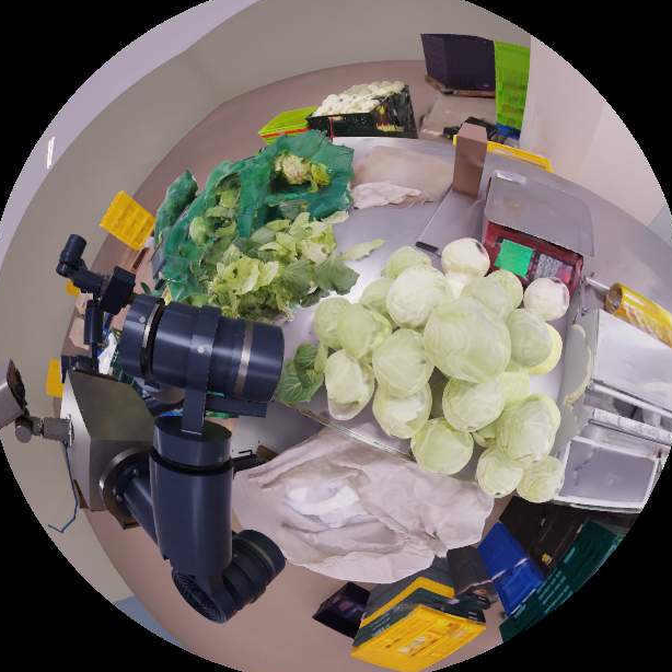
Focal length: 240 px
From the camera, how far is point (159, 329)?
14.9 cm
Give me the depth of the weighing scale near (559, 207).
40.9 cm
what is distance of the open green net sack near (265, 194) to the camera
78.7 cm
